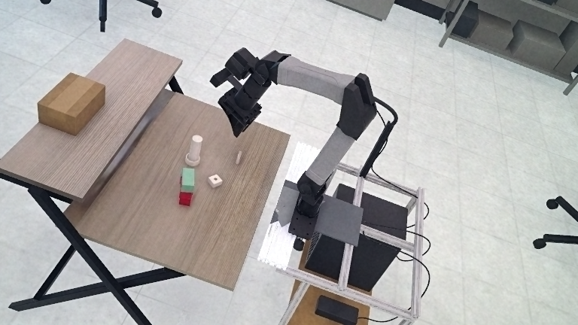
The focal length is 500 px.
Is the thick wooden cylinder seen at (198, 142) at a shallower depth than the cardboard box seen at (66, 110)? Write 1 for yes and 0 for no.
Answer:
0
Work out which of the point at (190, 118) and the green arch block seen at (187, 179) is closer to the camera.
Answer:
the green arch block seen at (187, 179)
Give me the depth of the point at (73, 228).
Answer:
1.19 m
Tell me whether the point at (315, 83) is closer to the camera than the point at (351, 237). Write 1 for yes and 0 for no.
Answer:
1
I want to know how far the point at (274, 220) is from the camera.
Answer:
1.41 m
